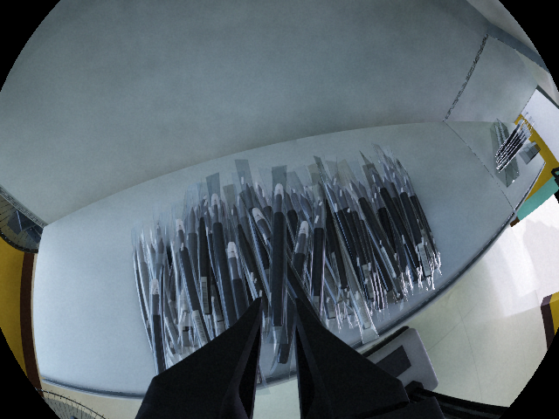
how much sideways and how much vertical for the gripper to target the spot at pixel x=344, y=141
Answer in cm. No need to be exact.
right: 10 centimetres, then up: 9 centimetres
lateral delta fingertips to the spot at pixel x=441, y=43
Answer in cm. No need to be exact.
right: 26 centimetres
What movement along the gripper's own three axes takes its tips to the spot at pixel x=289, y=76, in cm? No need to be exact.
right: 1 centimetre, then up: 17 centimetres, then forward: 16 centimetres
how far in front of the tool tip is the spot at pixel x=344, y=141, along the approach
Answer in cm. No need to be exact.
23 centimetres
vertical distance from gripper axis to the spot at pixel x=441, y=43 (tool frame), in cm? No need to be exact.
up: 28 centimetres
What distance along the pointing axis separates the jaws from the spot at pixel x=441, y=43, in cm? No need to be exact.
17 centimetres
